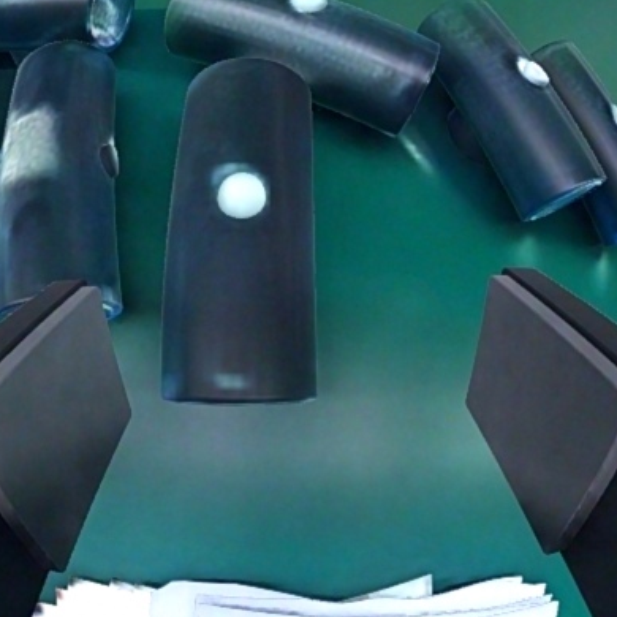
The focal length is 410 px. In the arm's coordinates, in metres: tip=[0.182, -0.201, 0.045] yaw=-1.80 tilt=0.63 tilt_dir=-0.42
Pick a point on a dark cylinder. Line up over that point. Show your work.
Dark cylinder: pixel (249, 209)
Where the gripper would land: (278, 364)
Gap right in the image ≈ -0.007 m
Gap up in the image ≈ 0.040 m
Image right, in the arm's axes = (cos(yaw), sin(yaw)) = (cos(-1.80), sin(-1.80)) = (-0.227, -0.974)
Image up, in the arm's axes = (-sin(yaw), cos(yaw)) = (0.974, -0.227)
Move = gap right × image right + gap up × image up = -0.007 × (-0.227, -0.974) + 0.040 × (0.974, -0.227) = (0.041, -0.002) m
New position = tip + move = (0.182, -0.201) + (0.041, -0.002) = (0.223, -0.203) m
Length of the move = √(0.041² + (-0.002)²) = 0.041 m
Already lined up (within 0.02 m)? 0.041 ≥ 0.02, so no
